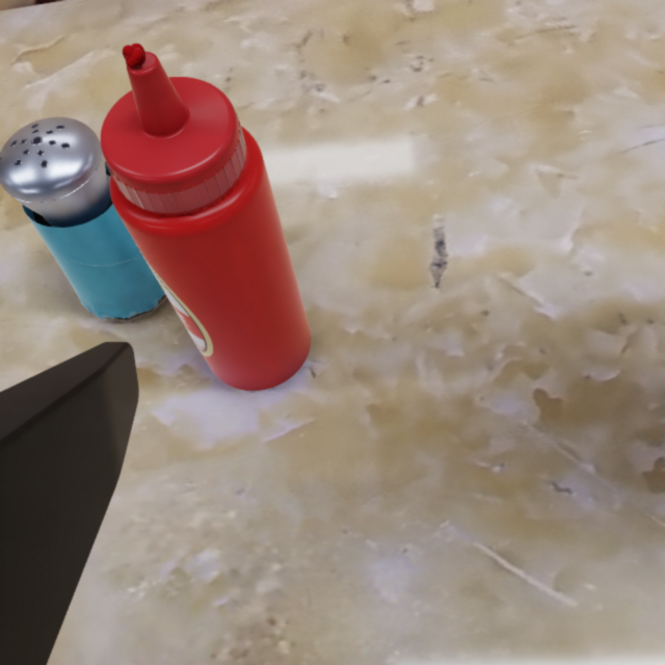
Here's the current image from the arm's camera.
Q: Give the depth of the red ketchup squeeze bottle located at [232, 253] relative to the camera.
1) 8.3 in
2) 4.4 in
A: 1
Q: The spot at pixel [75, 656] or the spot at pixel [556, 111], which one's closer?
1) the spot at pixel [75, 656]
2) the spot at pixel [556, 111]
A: 1
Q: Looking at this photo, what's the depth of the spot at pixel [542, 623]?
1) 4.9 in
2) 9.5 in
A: 2
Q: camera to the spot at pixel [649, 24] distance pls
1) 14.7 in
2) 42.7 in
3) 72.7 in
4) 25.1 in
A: 1
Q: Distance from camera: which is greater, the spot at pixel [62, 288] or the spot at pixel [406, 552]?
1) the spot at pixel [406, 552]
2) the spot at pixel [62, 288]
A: 2
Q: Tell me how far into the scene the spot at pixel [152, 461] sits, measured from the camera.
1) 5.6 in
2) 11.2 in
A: 2
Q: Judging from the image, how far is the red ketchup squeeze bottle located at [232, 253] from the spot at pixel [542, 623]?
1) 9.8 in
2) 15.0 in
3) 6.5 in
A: 3
